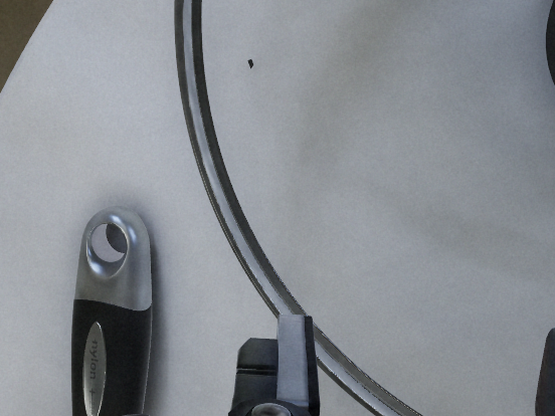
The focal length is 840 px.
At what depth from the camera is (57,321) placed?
0.334 metres

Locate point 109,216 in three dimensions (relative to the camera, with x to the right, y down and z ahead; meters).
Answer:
(-0.060, 0.003, 0.297)

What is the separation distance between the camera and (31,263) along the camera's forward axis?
33.0 cm

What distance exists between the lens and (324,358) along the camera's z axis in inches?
9.09

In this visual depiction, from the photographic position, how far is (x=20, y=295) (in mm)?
336

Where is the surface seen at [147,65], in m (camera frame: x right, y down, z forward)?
(-0.045, -0.049, 0.291)

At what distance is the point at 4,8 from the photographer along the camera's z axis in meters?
1.142

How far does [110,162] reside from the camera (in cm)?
30.6

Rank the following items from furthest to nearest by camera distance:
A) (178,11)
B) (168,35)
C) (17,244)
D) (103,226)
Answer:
1. (17,244)
2. (103,226)
3. (168,35)
4. (178,11)

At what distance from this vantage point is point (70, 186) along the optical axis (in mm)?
315

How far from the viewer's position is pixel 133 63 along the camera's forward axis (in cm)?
29.3

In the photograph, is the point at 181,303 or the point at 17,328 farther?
the point at 17,328

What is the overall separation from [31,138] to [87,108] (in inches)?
1.11

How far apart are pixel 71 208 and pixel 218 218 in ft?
0.338

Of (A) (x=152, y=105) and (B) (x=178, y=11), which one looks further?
(A) (x=152, y=105)

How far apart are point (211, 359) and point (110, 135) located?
0.300 ft

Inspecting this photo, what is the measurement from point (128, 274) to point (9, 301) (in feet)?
0.237

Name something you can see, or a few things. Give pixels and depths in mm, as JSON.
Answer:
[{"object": "black spoon", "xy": [121, 333], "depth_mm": 298}]
